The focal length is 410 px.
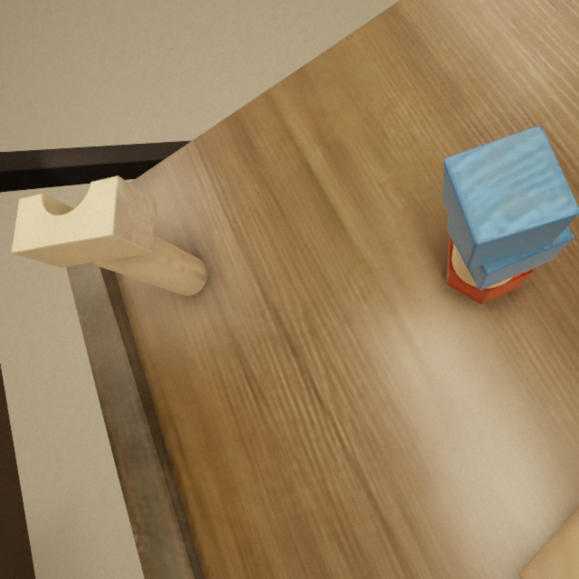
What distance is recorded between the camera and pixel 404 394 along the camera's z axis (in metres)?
0.236

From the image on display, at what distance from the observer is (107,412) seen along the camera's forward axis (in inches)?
11.88

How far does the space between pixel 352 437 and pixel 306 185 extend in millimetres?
169

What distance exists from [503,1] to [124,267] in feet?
0.966

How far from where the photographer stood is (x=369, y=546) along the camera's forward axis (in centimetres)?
22.5

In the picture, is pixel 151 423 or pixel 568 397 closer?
pixel 568 397

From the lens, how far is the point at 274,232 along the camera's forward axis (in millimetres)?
287

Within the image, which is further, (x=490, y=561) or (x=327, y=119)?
(x=327, y=119)

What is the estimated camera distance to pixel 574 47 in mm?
245

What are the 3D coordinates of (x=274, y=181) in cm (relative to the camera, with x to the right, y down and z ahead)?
(-1.1, -7.9, 29.6)

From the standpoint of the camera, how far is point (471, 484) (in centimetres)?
21.5

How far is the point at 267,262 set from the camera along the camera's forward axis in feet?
0.932

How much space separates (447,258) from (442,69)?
131 millimetres

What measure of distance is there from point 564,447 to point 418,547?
92 mm

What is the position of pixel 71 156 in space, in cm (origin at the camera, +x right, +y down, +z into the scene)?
(-16.6, -10.2, 31.1)

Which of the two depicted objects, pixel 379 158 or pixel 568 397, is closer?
pixel 568 397

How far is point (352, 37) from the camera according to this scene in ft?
0.984
